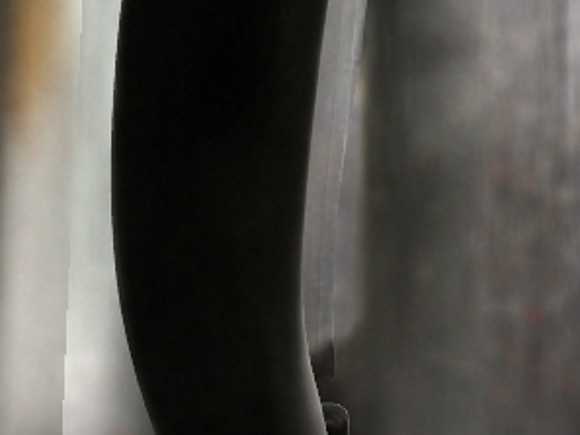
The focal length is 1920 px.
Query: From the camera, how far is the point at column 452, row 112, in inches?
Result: about 14.0 inches
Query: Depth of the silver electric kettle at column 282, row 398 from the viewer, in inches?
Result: about 12.1 inches
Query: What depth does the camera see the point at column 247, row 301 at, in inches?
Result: about 11.5 inches
